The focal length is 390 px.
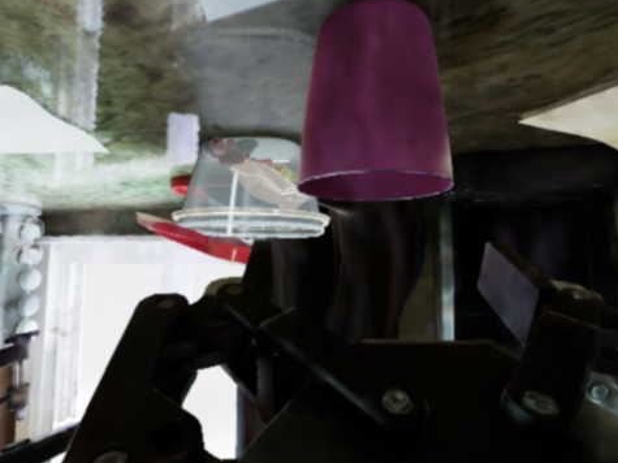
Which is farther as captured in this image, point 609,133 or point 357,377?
point 609,133

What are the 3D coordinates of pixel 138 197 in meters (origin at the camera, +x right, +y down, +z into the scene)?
(-0.336, -0.068, 0.747)

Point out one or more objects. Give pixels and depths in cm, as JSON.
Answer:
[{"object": "clear plastic bowl", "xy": [245, 185], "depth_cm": 35.0}, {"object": "purple cup", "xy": [396, 107], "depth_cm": 16.4}, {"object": "red kitchen utensil", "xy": [227, 251], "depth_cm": 32.3}]

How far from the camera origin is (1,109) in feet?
0.999

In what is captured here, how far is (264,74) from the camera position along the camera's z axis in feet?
0.834

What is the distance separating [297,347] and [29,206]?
102.5 cm

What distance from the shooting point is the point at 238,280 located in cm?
12.9

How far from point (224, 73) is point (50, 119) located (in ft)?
0.601

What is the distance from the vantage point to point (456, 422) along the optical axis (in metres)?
0.075

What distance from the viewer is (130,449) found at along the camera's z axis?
6.5cm

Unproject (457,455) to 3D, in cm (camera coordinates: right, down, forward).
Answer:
(2.6, 3.9, 6.8)

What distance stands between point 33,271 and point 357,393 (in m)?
1.031

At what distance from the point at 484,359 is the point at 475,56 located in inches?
7.98

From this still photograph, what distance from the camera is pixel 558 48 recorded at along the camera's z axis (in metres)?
0.226

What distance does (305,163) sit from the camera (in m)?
0.182

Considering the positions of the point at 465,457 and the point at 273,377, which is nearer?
the point at 465,457

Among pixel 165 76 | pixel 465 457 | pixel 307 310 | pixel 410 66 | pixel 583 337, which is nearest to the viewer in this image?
pixel 465 457

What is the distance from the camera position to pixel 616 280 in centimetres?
42.4
